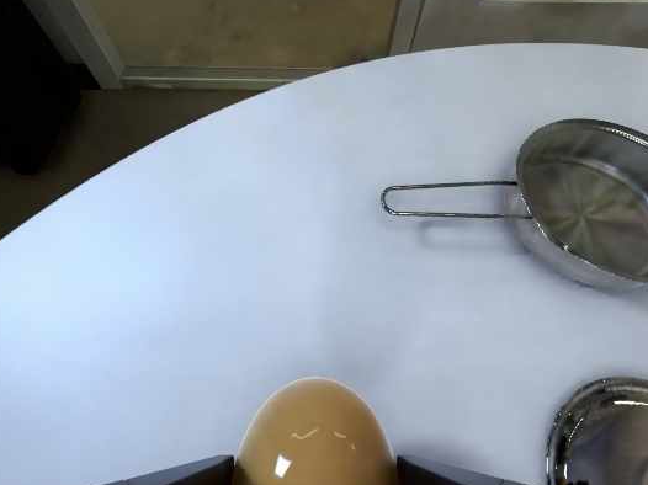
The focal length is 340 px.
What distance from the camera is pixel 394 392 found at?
0.516 feet

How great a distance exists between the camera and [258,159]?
0.690ft

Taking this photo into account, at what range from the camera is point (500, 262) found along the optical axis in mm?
185

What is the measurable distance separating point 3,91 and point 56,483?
114.4 centimetres

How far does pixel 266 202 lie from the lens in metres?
0.197

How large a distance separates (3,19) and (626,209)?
133.6 centimetres

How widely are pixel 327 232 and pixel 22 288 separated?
159mm

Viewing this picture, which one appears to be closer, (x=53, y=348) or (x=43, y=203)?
(x=53, y=348)

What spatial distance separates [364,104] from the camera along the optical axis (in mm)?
234

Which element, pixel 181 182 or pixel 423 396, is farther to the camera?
pixel 181 182

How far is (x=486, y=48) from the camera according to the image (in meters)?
0.263

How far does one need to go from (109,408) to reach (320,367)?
9.4 centimetres

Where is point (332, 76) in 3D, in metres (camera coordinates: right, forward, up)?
(0.005, 0.245, 0.124)

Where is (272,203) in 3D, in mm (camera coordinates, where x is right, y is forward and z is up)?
(-30, 197, 23)

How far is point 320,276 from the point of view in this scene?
17.9 cm

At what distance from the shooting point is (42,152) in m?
0.993

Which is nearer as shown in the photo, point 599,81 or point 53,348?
point 53,348
